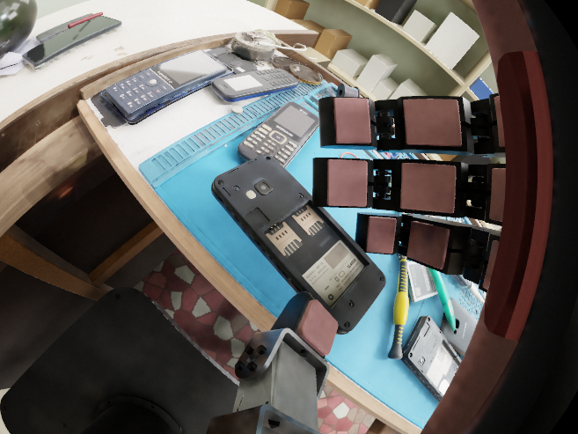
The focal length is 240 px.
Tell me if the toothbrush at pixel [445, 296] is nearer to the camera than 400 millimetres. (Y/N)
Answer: Y
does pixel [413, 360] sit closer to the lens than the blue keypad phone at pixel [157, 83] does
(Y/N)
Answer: Y
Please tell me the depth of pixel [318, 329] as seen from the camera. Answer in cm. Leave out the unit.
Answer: 10.0
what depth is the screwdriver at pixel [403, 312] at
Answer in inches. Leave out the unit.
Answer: 7.2
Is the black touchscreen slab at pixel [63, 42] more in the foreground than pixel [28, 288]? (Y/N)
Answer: Y
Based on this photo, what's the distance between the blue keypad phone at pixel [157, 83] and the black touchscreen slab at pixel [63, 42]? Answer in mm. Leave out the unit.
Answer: 238
